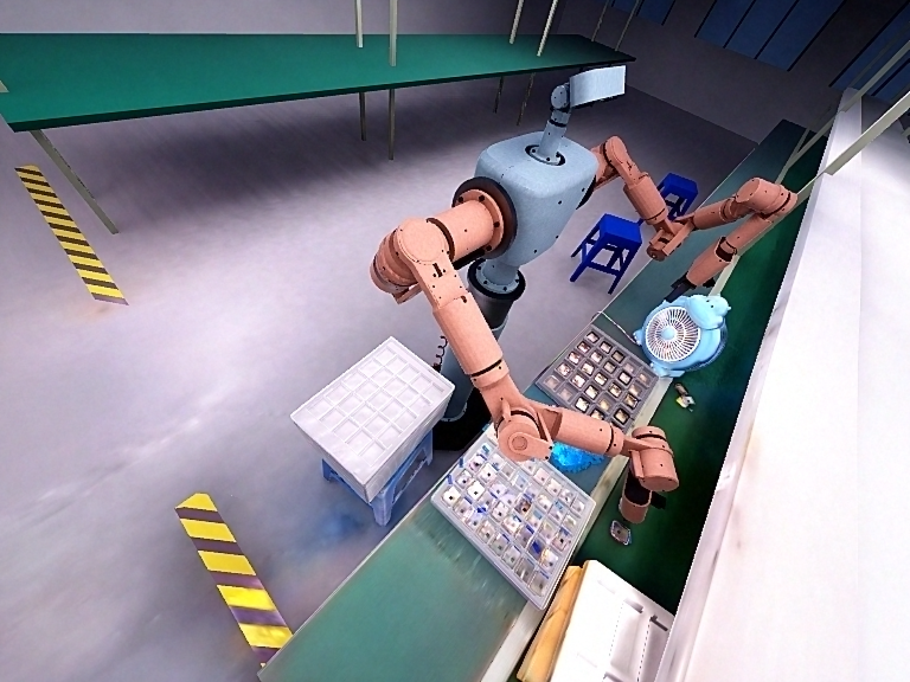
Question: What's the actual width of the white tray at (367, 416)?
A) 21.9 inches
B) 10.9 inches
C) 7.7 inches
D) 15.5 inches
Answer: D) 15.5 inches

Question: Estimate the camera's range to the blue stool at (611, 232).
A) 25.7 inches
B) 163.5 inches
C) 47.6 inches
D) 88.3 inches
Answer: D) 88.3 inches

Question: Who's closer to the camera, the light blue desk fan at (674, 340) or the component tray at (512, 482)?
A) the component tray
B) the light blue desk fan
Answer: A) the component tray

